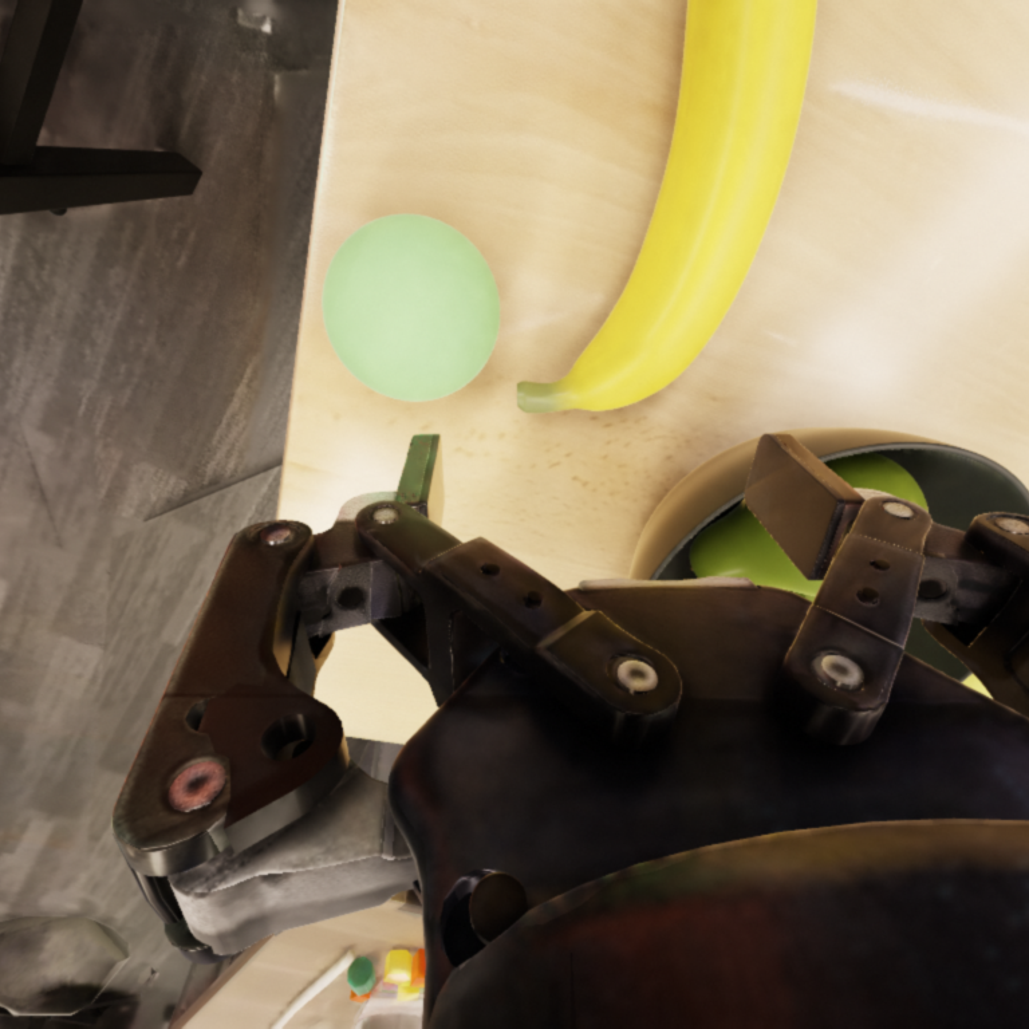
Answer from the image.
<question>Do you know how wide the green ball at (378, 323) is?
[A] 2.2 in
[B] 4.1 in</question>
<answer>A</answer>
